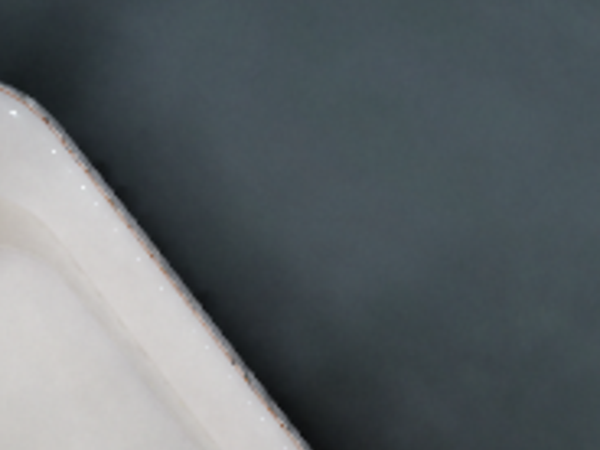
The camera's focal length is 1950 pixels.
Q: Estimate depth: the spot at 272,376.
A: 7.8 inches
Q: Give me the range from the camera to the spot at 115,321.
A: 7.6 inches
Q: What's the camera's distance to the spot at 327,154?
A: 7.7 inches
